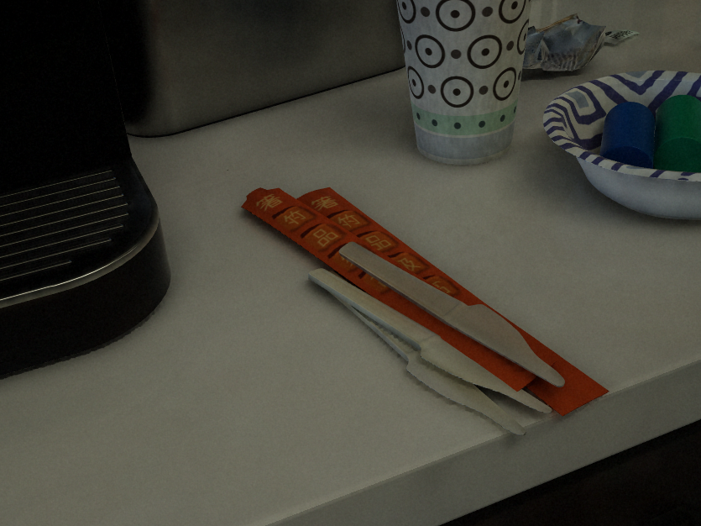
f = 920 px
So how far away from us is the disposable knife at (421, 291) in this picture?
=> 17.4 inches
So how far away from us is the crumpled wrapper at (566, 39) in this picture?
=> 26.6 inches
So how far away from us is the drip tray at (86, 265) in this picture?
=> 16.7 inches
